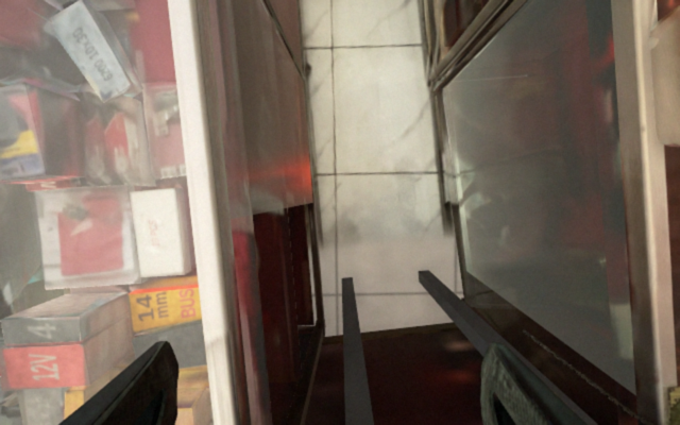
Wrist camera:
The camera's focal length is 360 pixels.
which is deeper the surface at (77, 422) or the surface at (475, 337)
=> surface at (475, 337)
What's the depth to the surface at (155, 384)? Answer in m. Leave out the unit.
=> 0.094
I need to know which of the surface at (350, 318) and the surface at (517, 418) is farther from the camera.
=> surface at (350, 318)
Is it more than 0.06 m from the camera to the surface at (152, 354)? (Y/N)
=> Y
